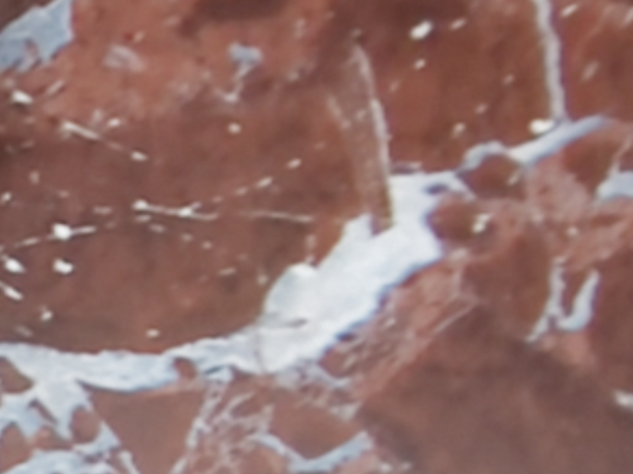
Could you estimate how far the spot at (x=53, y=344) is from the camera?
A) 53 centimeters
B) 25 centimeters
B)
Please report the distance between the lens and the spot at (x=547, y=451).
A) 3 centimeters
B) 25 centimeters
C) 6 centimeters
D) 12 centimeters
B)
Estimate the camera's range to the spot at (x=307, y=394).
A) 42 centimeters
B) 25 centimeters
B)
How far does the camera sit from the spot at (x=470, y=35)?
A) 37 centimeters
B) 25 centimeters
B)
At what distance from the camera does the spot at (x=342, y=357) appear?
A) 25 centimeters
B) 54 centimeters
A)
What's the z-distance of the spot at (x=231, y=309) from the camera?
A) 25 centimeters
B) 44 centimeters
A)
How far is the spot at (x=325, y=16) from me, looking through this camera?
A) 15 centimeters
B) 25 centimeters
B)
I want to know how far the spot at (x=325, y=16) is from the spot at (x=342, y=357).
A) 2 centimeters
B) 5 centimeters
B)
